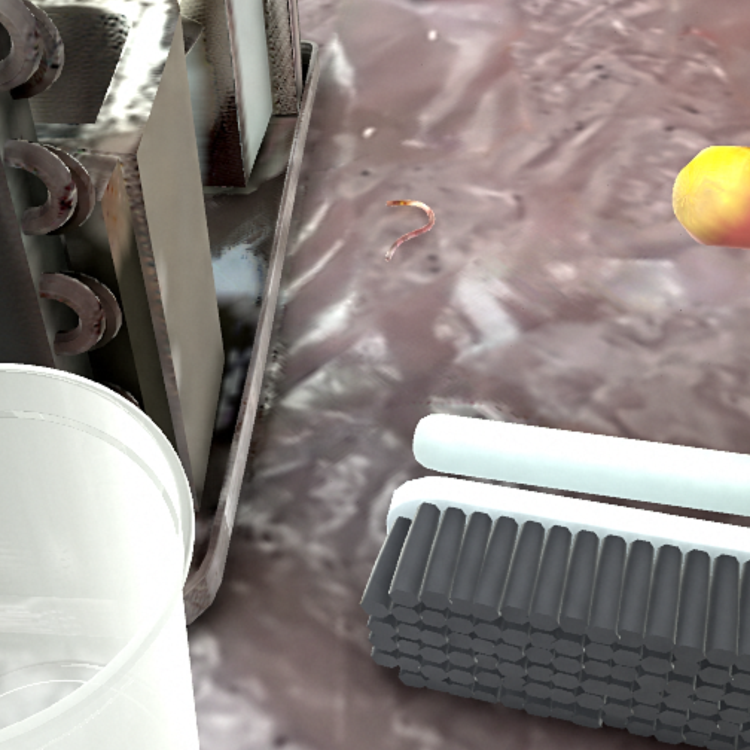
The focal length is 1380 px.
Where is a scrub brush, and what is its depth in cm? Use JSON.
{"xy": [551, 637], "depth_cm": 37.5}
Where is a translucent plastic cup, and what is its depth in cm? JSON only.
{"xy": [42, 566], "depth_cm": 40.6}
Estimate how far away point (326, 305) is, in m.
0.547
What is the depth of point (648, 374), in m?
0.503
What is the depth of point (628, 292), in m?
0.535
